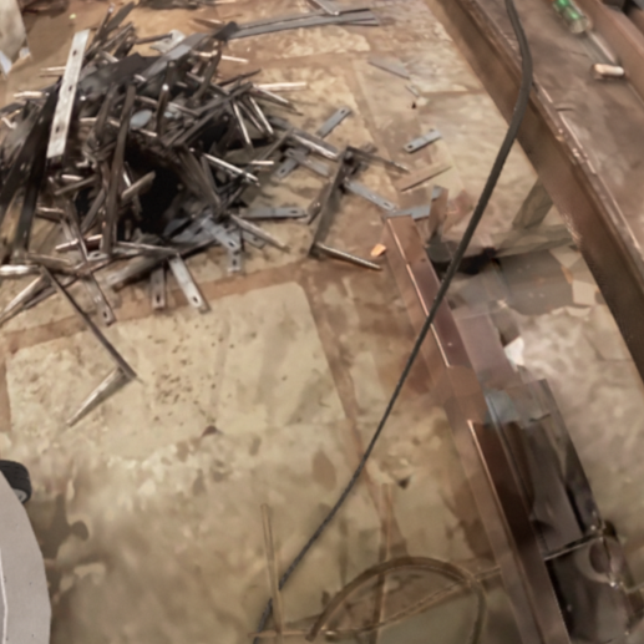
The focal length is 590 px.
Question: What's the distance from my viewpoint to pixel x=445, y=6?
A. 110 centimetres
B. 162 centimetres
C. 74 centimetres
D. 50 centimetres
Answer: D

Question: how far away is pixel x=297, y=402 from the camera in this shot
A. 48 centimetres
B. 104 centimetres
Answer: B

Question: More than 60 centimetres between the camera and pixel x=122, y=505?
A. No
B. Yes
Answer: B

